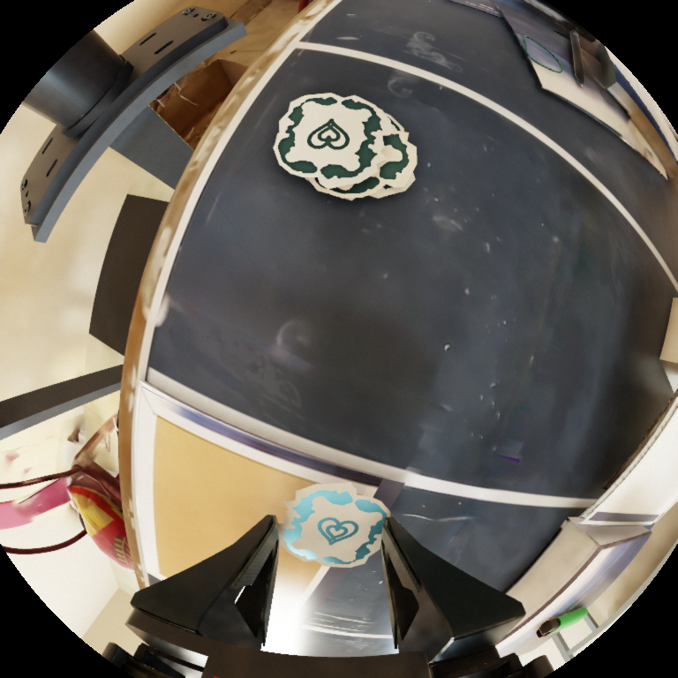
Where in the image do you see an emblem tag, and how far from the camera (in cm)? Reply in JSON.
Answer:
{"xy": [350, 136], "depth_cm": 10.2}

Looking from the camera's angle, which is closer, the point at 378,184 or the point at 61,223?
the point at 378,184

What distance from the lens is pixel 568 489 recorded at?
0.13m

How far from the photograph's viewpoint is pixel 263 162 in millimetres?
111

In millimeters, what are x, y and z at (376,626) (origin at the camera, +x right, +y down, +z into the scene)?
(34, 262, 147)

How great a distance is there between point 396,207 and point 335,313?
0.185 ft

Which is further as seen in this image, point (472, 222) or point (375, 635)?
point (375, 635)

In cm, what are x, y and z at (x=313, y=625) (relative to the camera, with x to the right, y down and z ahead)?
(-2.3, 25.9, 14.8)

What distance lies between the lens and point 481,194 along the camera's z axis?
0.11 meters

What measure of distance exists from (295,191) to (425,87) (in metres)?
0.10

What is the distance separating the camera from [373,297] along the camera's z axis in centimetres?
11.7

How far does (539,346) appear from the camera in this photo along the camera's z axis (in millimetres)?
118

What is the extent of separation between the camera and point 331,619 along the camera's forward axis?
14.6cm

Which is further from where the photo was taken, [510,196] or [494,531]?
[494,531]

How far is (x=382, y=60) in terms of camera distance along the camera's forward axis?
101 mm

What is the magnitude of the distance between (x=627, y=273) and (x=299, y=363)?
0.23 metres

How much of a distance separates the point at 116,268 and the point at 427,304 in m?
1.11

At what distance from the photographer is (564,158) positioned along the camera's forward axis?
0.344 feet
